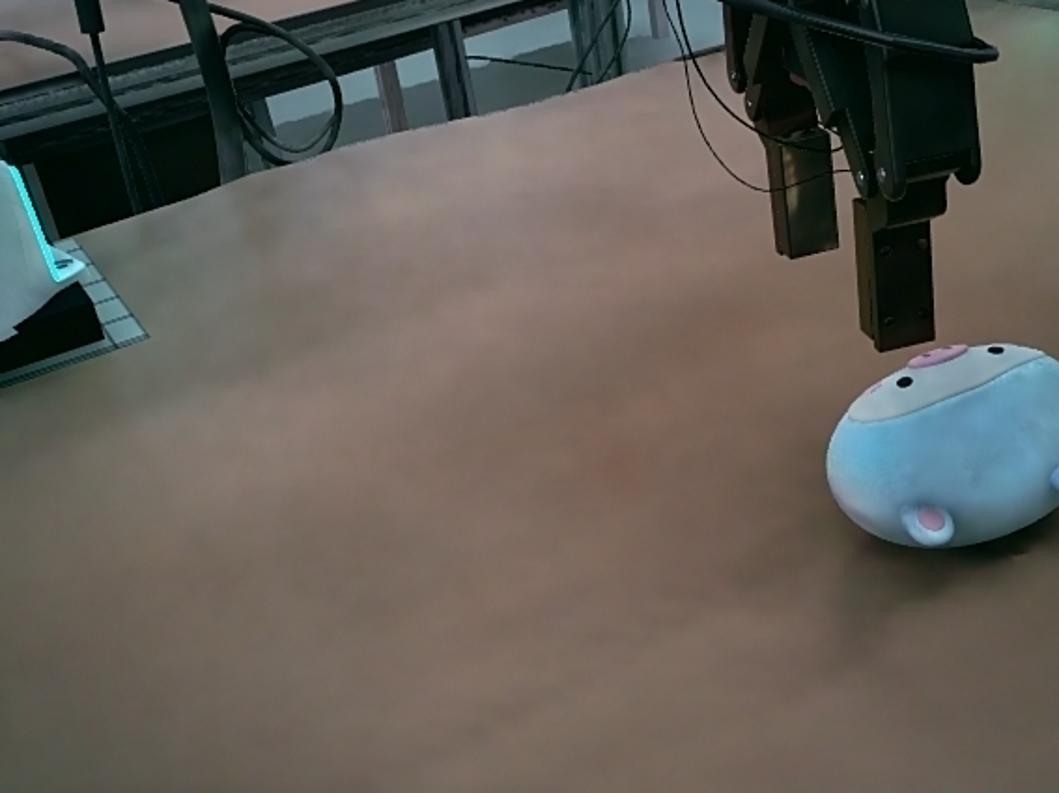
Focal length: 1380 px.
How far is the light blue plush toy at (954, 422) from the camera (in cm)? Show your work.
Physical size ≈ 7.6 cm
Opposite edges: (930, 350), (993, 538)
Apparent size = √((993 − 930)² + (538 − 350)²) = 198 px
Depth = focal length × physical size ÷ apparent size = 1380 × 7.6 ÷ 198 = 53.0 cm
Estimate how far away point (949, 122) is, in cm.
38.7
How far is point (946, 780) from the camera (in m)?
0.438
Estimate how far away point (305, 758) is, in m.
0.489
